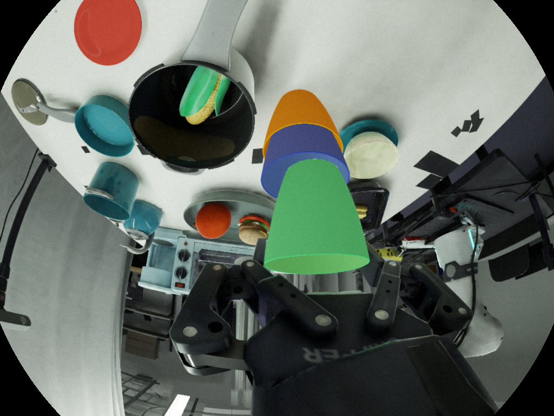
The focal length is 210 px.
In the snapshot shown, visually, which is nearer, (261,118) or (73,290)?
(261,118)

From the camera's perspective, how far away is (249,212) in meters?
0.484

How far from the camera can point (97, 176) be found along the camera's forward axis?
284mm

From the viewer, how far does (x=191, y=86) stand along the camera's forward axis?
164 millimetres

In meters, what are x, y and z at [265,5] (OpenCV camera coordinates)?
(-0.010, -0.179, 0.121)

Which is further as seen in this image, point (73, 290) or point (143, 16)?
point (73, 290)

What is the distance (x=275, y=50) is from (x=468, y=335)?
72.9 cm

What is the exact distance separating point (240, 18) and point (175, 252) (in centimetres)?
73.2

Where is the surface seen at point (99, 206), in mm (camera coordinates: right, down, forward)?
(-392, -3, 338)

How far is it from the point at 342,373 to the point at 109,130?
1.254 feet

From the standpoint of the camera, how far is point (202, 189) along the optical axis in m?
0.408

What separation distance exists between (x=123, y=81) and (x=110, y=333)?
1.540 meters

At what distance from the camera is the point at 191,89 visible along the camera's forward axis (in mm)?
164

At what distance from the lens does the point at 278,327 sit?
7.2cm

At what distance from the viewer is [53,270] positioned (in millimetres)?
543

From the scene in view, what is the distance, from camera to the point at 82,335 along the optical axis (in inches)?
24.88

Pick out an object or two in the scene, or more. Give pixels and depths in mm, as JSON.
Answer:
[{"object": "small teal frying pan", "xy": [110, 130], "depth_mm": 237}, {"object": "teal pot", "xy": [107, 184], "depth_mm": 285}, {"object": "red plate", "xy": [120, 34], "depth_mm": 116}, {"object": "orange cup", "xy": [314, 109], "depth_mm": 172}, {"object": "green cup", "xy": [323, 244], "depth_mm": 114}, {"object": "pale bowl", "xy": [382, 152], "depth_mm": 271}]

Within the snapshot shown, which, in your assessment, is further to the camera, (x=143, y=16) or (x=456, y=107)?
(x=456, y=107)
